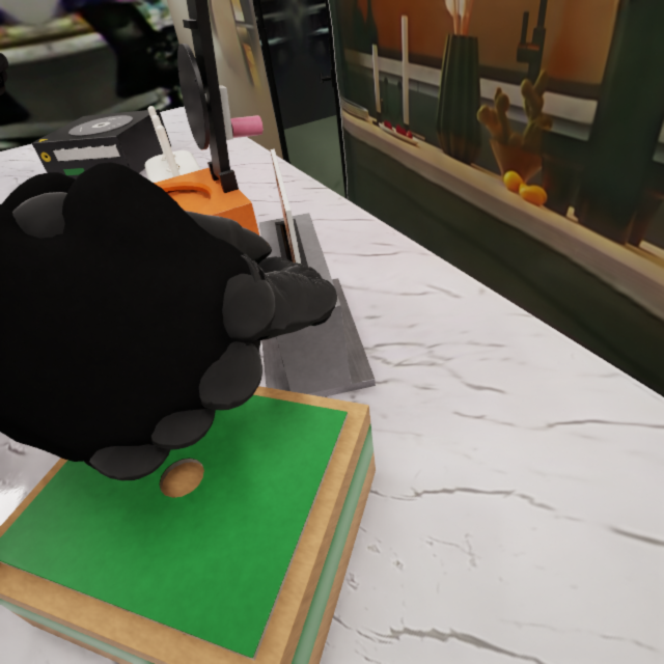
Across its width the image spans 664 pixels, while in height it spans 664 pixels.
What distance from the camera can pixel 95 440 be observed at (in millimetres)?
147

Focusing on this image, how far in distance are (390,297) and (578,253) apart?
31.7cm

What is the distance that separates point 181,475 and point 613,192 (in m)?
0.562

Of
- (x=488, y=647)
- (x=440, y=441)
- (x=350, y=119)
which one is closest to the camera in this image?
(x=488, y=647)

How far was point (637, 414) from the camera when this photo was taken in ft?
1.087

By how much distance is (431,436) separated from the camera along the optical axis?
338 millimetres

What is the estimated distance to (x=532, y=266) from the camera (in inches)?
28.18

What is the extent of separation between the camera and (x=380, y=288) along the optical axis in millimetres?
491

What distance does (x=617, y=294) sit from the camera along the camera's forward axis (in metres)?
0.581

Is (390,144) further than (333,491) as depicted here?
Yes

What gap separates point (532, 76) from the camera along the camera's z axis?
1.957ft

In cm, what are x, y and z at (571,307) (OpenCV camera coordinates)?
(34.9, -3.6, 66.6)

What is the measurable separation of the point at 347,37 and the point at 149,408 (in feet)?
3.830

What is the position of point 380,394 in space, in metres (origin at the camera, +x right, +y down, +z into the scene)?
(0.040, 0.052, 0.376)

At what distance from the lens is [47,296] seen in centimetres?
12.6

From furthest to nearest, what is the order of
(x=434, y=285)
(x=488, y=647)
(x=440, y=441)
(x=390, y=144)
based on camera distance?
(x=390, y=144)
(x=434, y=285)
(x=440, y=441)
(x=488, y=647)

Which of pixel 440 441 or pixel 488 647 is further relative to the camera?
pixel 440 441

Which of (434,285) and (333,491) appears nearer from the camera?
(333,491)

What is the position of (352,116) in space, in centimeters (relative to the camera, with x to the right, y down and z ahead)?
(5.2, -55.8, 118.4)

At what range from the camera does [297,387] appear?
367mm

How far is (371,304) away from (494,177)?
406mm

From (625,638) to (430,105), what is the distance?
0.833m

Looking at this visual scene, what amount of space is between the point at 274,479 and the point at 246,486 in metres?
0.015
